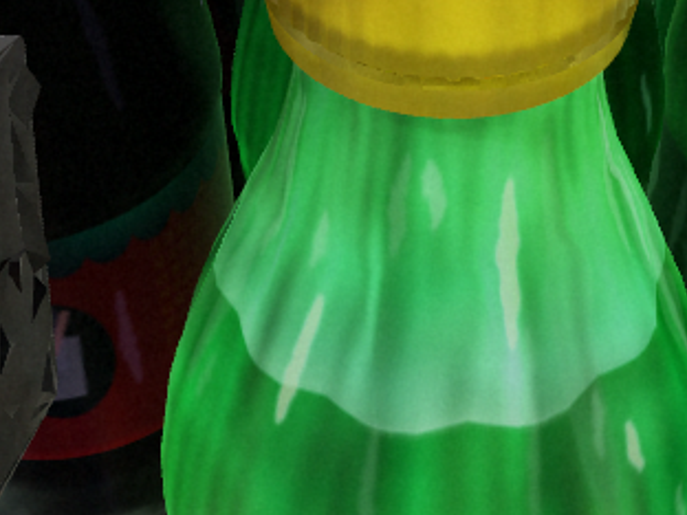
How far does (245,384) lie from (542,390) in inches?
1.07

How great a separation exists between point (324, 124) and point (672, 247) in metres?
0.112

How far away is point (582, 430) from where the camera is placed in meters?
0.123

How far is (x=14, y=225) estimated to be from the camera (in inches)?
3.41

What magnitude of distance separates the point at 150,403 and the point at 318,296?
104 mm

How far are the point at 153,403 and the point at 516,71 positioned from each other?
130 mm

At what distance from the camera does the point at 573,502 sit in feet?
0.408

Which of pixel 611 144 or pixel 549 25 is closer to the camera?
pixel 549 25

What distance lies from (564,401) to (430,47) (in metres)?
0.037

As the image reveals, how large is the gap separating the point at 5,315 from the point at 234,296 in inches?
1.77

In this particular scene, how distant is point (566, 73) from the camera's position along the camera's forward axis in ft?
0.335

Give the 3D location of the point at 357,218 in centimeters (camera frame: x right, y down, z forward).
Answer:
(0.1, -0.3, 11.4)

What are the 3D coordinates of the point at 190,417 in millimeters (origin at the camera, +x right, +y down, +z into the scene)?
(-15, 16, 137)

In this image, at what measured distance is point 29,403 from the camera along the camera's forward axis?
90mm

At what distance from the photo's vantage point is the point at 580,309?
4.68 inches

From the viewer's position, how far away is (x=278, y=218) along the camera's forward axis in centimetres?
12.1

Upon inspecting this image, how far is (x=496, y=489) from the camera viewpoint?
0.122 m

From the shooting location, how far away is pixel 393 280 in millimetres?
114

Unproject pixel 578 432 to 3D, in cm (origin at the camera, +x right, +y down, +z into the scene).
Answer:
(2.1, 1.5, 12.2)
